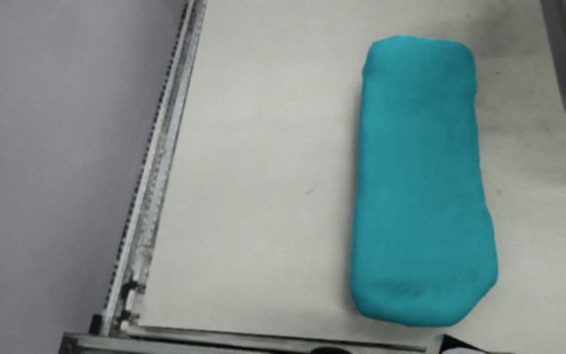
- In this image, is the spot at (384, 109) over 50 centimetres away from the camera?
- Nope.
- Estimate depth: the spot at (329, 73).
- Roughly 46.1 centimetres.
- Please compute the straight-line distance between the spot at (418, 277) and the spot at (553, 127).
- Roughly 21.0 centimetres.
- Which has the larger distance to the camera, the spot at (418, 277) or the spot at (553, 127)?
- The spot at (553, 127).
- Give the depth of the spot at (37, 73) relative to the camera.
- Roughly 35.7 centimetres.
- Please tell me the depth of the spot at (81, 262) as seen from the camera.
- Roughly 41.3 centimetres.
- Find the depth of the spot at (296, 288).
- Roughly 36.7 centimetres.
